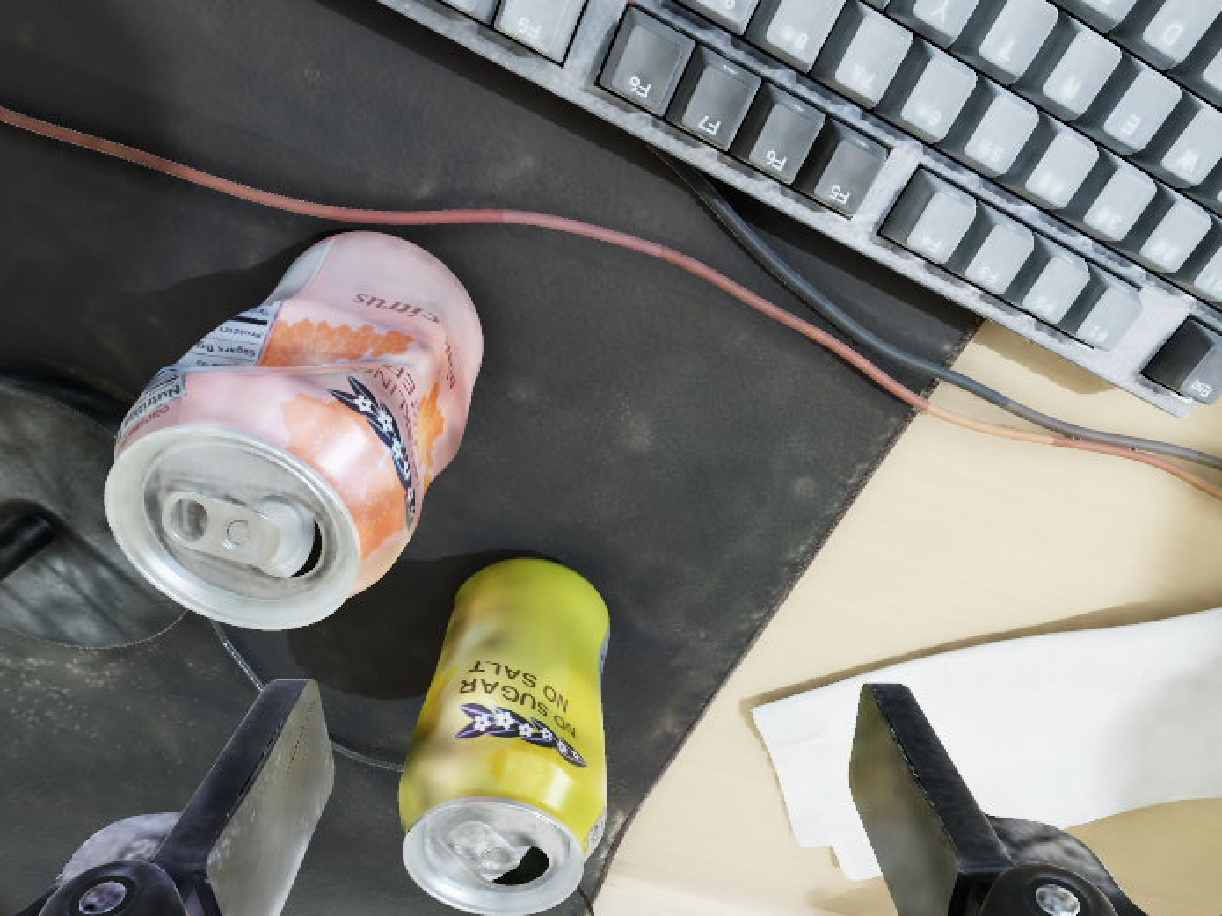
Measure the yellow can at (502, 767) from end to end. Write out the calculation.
True span ≈ 12.2 cm
Edges: (500, 915), (507, 559)
Span in the image = √((507 − 500)² + (915 − 559)²) = 356 px
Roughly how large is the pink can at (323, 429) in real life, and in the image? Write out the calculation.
True span ≈ 12.0 cm
Edges: (145, 576), (474, 306)
Span in the image = √((474 − 145)² + (576 − 306)²) = 426 px
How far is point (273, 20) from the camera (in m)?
0.22
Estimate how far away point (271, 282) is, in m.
0.26
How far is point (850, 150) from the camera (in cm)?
19.5
